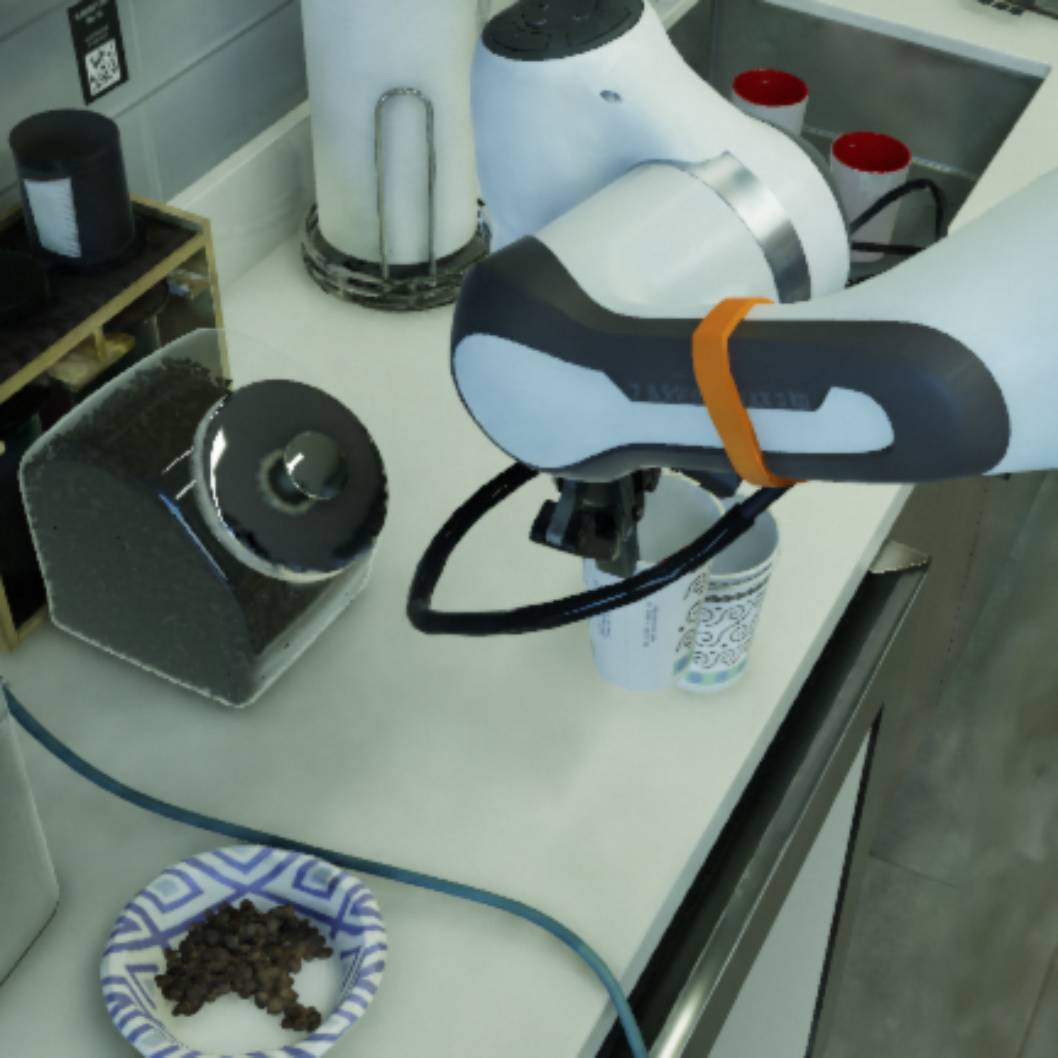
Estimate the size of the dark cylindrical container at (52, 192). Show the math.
Real span ≈ 11.0 cm
Opposite edges: (66, 108), (87, 273)
Apparent span = √((87 - 66)² + (273 - 108)²) = 166 px
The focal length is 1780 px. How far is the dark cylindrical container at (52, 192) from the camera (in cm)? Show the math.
Depth = focal length × real span / apparent span = 1780 × 11.0 / 166 = 118.0 cm
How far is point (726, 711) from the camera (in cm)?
121.2
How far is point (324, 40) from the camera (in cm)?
138.0
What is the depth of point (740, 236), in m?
0.702
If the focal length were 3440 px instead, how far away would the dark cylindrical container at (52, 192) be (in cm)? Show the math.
Depth = focal length × real span / apparent span = 3440 × 11.0 / 166 = 228.0 cm
